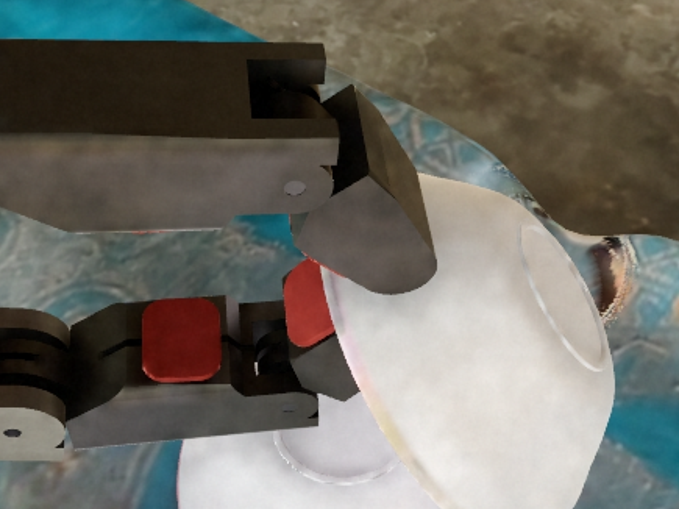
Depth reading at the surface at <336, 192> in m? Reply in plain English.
Depth: 0.281 meters.
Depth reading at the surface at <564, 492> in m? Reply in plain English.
Depth: 0.347 meters.
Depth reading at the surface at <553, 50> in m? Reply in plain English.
Depth: 1.245 meters.
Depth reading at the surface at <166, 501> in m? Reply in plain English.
Depth: 0.448 meters.
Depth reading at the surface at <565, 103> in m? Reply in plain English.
Depth: 1.193 meters.
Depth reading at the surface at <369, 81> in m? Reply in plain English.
Depth: 1.241 meters.
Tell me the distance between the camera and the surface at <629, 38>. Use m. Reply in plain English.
Close to 1.246 meters.
